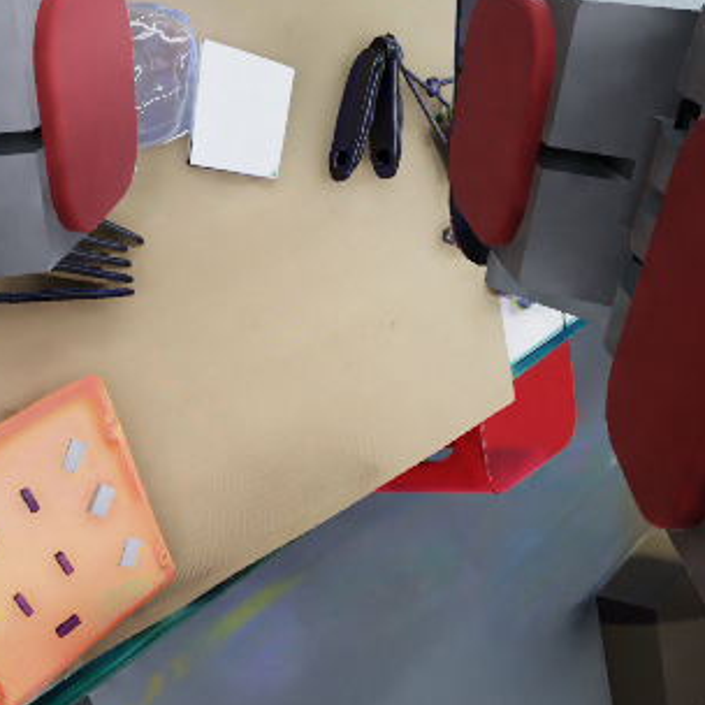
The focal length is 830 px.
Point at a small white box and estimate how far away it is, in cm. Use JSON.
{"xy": [256, 128], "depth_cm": 58.1}
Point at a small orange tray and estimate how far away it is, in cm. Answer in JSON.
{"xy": [1, 504], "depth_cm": 47.0}
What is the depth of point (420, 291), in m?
0.728
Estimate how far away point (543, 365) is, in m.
1.447
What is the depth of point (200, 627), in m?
1.584
